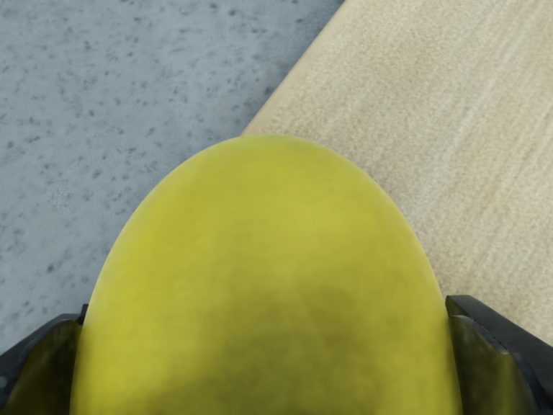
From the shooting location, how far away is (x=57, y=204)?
0.189m

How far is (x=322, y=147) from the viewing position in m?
0.112

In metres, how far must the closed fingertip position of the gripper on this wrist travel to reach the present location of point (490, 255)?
0.069

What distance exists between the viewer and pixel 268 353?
0.266ft

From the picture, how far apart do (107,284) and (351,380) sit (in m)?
0.039

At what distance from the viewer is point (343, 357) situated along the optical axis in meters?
0.082

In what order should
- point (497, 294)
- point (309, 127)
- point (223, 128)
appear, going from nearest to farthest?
point (497, 294)
point (309, 127)
point (223, 128)

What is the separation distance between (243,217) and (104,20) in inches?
5.88

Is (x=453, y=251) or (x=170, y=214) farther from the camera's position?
(x=453, y=251)

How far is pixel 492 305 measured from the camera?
154mm

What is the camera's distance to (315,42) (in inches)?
7.41

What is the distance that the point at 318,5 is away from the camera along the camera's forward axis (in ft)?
0.710

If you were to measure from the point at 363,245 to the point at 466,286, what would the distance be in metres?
0.073

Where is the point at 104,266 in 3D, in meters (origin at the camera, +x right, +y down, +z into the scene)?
(-0.027, 0.009, 0.104)

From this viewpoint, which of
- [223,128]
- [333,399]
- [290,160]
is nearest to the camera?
[333,399]

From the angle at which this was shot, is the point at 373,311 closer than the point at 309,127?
Yes

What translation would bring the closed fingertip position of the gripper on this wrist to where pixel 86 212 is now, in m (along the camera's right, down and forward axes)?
(-0.053, -0.023, 0.070)

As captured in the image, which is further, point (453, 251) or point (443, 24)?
point (443, 24)

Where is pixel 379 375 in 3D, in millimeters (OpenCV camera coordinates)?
(13, 21, 84)

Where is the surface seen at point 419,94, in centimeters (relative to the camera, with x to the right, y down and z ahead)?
(3.9, -3.1, 17.9)

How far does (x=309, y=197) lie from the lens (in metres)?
0.095

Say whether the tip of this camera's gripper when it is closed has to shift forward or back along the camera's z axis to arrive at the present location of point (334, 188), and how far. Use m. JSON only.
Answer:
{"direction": "back", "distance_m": 0.019}

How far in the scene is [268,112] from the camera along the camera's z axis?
17.8 cm

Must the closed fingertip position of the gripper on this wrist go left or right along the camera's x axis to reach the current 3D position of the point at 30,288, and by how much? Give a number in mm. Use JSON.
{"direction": "left", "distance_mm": 65}

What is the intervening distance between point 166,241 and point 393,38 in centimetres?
11.9

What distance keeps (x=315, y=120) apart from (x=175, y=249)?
0.307 ft

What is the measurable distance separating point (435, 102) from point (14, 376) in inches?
5.21
